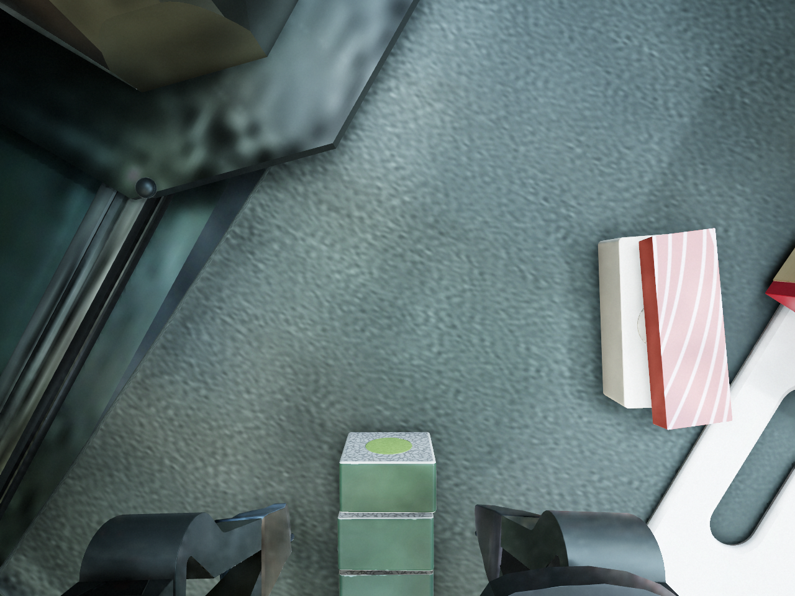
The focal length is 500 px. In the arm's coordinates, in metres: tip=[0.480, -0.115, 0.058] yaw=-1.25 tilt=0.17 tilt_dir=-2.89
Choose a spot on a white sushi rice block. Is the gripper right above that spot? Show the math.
White sushi rice block: pixel (615, 256)
Where the gripper would land: (386, 504)
Offset right in the image ≈ 0.093 m
Offset up in the image ≈ 0.096 m
Image right, in the arm's axes = (cos(yaw), sin(yaw)) = (cos(-1.25), sin(-1.25)) = (0.315, -0.949)
Image up, in the arm's axes = (-sin(yaw), cos(yaw)) = (0.949, 0.315)
Move = offset right × image right + offset up × image up = 0.093 × (0.315, -0.949) + 0.096 × (0.949, 0.315) = (0.120, -0.058) m
Goal = tip + move = (0.480, -0.115) + (0.120, -0.058) = (0.600, -0.173) m
Length of the move = √(0.120² + (-0.058)²) = 0.133 m
Lined up (within 0.02 m)? 0.133 ≥ 0.02, so no
